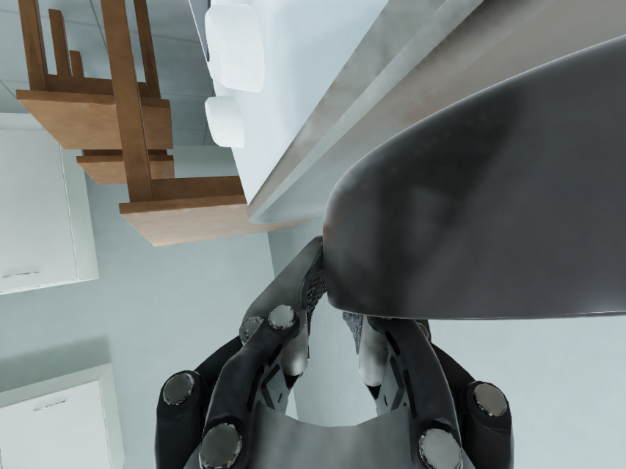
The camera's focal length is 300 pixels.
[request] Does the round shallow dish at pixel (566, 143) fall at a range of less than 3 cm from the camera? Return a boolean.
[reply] False
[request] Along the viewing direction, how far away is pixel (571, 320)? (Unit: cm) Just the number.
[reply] 55.0
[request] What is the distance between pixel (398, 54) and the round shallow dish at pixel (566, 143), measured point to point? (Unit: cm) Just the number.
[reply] 3.6
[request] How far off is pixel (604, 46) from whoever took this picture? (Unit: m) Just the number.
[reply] 0.049
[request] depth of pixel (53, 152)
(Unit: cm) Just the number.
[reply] 157.4
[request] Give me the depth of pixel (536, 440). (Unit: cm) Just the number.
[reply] 64.2
